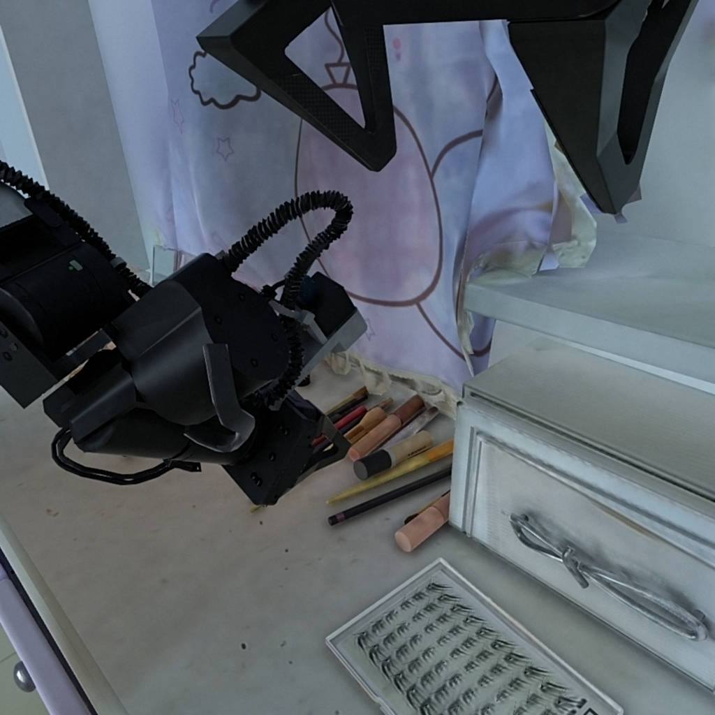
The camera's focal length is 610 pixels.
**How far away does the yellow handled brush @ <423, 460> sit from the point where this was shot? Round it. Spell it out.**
Fifty-four centimetres.

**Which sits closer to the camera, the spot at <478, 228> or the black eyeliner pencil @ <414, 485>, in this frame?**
The spot at <478, 228>.

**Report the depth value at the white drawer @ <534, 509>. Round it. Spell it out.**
Forty centimetres.

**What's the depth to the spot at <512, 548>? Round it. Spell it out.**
Forty-three centimetres.

